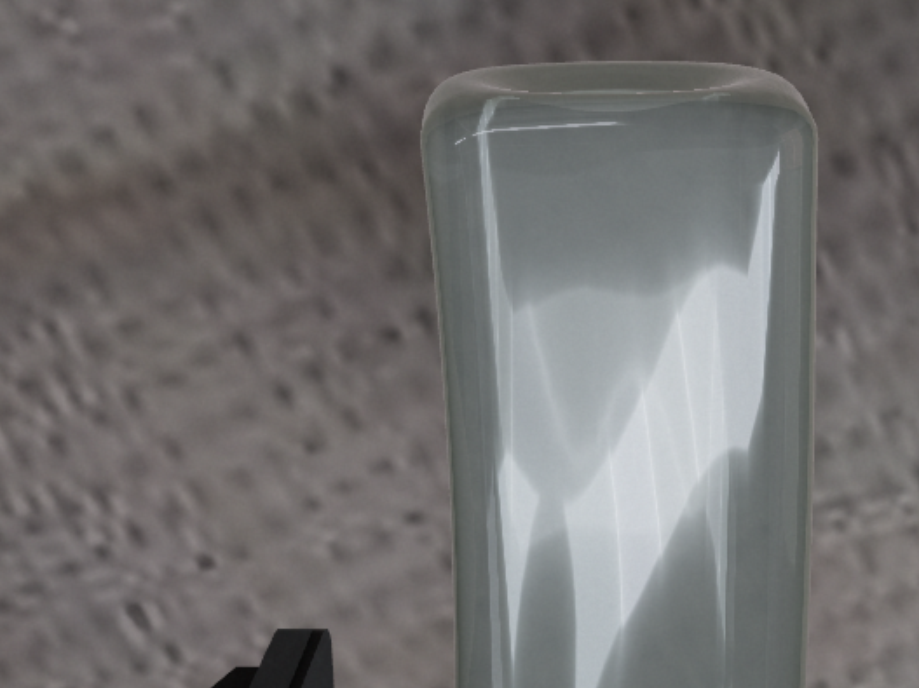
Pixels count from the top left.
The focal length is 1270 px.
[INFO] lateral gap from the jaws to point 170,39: 8.1 cm left
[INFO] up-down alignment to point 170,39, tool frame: 8.6 cm up
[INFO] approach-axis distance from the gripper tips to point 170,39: 6.1 cm
